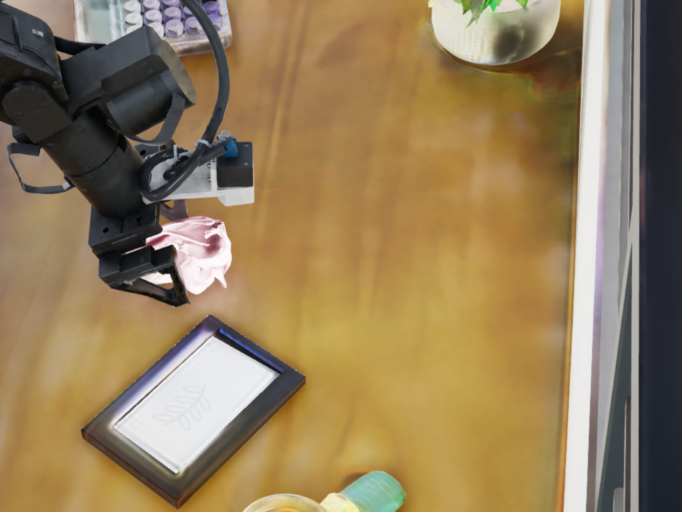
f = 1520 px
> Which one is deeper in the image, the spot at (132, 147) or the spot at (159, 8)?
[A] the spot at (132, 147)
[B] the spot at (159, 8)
B
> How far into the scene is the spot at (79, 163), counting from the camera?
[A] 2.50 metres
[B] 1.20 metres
B
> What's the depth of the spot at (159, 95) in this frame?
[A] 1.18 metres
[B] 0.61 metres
A
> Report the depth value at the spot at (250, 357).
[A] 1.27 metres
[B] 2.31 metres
A
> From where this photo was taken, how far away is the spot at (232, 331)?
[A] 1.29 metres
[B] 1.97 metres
A
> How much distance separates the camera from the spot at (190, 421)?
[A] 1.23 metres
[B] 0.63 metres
A
